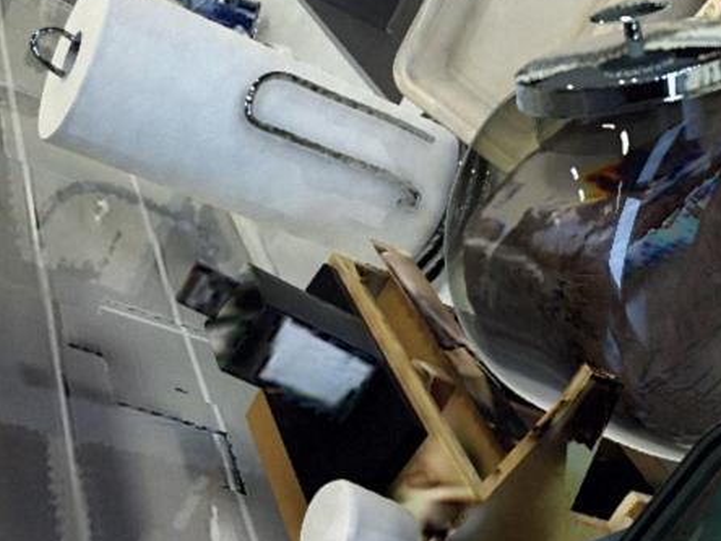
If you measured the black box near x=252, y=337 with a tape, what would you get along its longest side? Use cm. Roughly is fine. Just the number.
11
